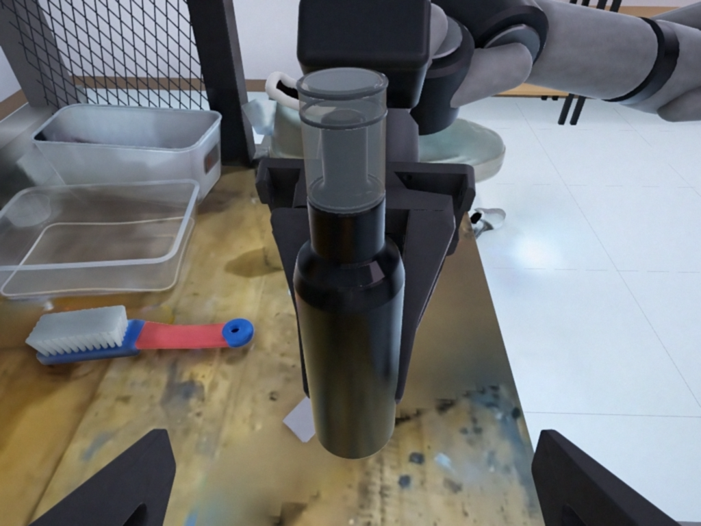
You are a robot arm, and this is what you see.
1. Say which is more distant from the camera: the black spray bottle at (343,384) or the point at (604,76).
the point at (604,76)
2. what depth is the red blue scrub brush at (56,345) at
around 12.4 inches
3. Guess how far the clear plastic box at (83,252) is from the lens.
around 16.7 inches
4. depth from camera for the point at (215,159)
around 19.2 inches
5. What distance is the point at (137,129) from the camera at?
around 20.0 inches
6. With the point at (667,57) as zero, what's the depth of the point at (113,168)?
around 4.4 inches
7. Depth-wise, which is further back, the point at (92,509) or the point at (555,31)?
the point at (555,31)
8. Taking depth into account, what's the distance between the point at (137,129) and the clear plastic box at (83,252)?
around 6.6 inches
